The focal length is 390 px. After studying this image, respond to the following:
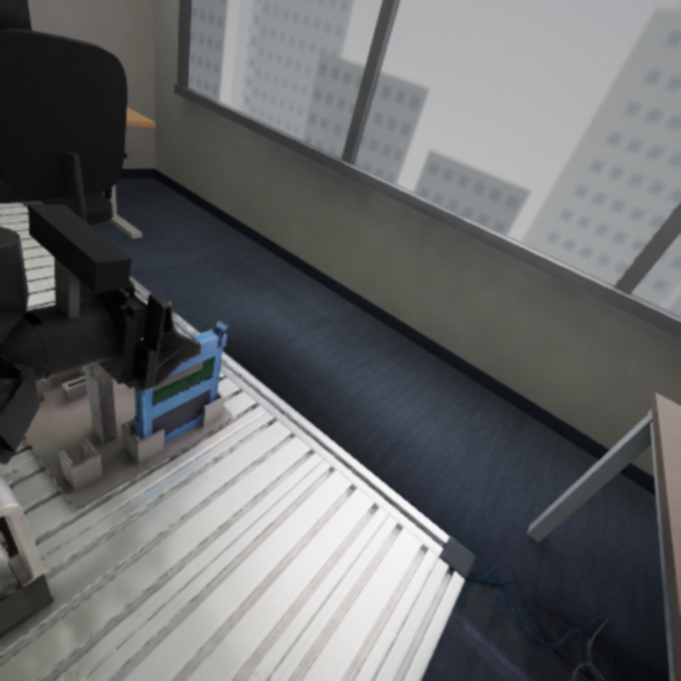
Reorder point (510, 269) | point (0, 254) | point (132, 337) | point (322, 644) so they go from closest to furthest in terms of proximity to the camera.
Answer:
point (0, 254), point (132, 337), point (322, 644), point (510, 269)

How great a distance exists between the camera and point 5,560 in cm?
33.2

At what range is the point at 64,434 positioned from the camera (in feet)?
1.613

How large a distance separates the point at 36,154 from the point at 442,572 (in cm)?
181.9

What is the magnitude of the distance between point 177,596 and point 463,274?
6.848 feet

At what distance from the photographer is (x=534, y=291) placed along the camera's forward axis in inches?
78.96

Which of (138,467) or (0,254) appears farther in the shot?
(138,467)

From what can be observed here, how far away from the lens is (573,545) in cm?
160.0

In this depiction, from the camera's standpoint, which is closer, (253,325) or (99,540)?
(99,540)

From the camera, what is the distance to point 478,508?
161.6 centimetres

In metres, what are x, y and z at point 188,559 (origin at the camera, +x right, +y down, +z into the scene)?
(-0.171, 0.246, 0.437)

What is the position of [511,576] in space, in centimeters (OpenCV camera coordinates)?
(62.4, 86.2, 141.8)

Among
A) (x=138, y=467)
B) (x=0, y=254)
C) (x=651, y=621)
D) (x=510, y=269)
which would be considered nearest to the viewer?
(x=0, y=254)

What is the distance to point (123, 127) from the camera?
5.236 feet

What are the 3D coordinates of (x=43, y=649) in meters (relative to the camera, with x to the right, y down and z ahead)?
(-0.260, 0.270, 0.340)

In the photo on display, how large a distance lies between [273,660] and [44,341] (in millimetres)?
358

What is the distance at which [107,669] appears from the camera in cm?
34.1

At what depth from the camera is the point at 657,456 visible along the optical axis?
0.976 m

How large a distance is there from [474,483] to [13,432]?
1772mm

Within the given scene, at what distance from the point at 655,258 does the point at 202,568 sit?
1.998 meters

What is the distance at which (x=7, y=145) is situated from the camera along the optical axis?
1.325 meters

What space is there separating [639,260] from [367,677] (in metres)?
1.918

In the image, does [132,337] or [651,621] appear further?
[651,621]
